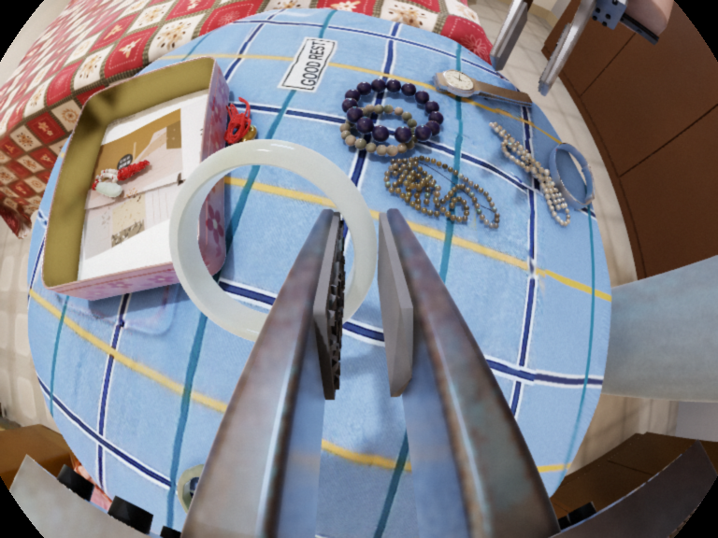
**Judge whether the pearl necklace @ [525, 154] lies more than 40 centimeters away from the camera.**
No

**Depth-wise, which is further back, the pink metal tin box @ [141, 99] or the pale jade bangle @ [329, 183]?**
pink metal tin box

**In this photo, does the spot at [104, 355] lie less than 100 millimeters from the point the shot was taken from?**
No

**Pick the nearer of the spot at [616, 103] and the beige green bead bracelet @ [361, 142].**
beige green bead bracelet @ [361, 142]

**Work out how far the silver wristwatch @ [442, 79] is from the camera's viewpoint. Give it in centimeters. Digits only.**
23.6

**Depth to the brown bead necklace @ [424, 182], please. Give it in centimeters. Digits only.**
21.1

